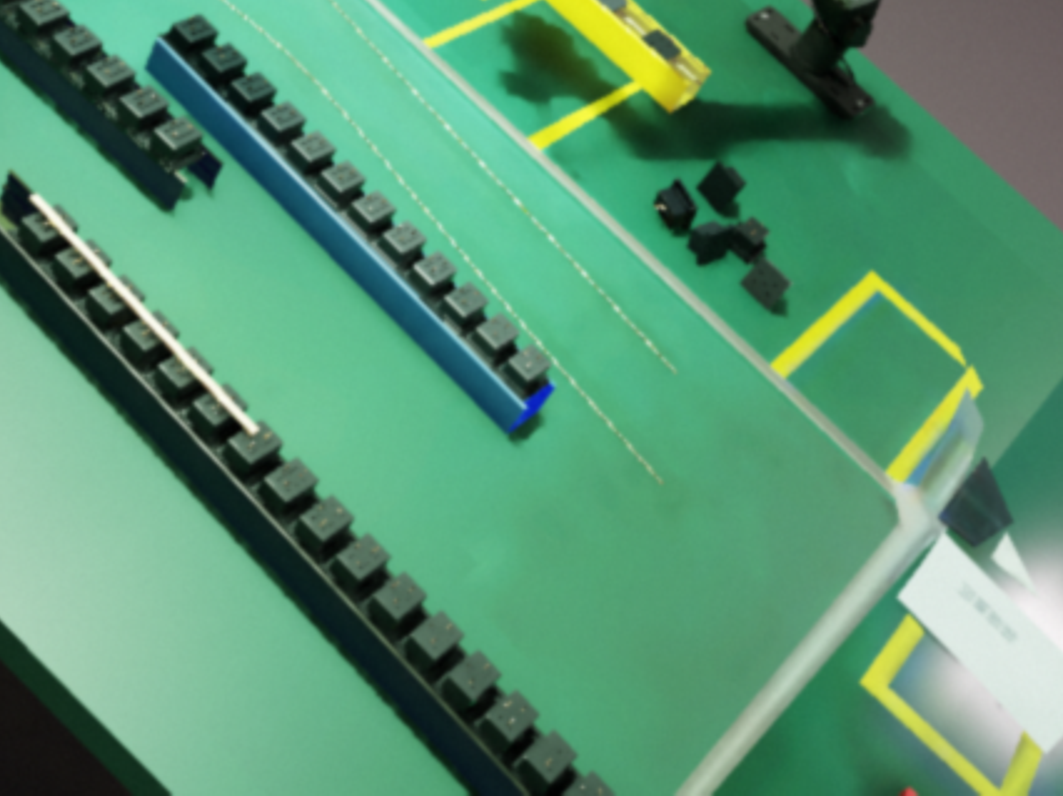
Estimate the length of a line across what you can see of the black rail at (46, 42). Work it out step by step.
Physical size ≈ 6.6 cm
Endpoints: (22, 69), (69, 18)
Apparent size = √((69 - 22)² + (69 - 18)²) = 69 px
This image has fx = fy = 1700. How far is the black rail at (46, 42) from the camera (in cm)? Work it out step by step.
Depth = focal length × physical size / apparent size = 1700 × 6.6 / 69 = 162.6 cm
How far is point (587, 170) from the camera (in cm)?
191.9
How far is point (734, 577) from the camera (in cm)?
162.1
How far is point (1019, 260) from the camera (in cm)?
223.5
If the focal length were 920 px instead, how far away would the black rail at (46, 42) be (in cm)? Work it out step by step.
Depth = focal length × physical size / apparent size = 920 × 6.6 / 69 = 88.0 cm
